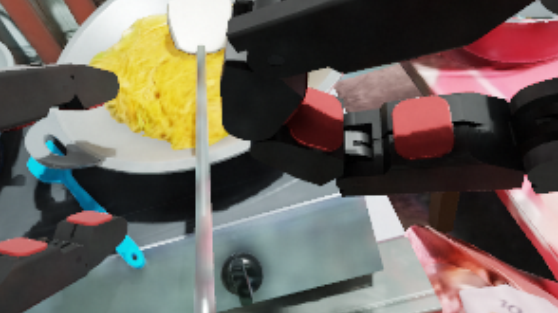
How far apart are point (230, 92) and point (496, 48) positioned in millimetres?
590

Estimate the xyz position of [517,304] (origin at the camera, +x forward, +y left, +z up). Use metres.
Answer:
(0.515, -0.250, -0.156)

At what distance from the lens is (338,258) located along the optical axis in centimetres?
46.9

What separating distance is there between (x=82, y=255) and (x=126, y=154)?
0.128 metres

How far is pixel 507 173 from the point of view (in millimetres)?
219

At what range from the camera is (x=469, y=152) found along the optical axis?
21.2cm

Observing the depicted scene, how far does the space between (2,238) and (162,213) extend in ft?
0.667

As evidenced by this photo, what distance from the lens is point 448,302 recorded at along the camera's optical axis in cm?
52.8

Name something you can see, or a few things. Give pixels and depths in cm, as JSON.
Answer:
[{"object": "metal spatula", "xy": [185, 23], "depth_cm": 49.3}, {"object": "stove knob", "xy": [245, 276], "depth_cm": 43.8}]

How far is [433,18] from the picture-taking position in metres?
0.133

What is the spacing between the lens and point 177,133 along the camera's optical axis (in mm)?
475

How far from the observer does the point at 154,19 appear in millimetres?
552

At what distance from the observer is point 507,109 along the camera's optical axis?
0.232 m

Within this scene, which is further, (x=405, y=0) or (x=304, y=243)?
(x=304, y=243)

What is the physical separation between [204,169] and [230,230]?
0.110 meters

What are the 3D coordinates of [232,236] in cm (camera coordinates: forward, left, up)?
(45.3, 5.2, -8.1)
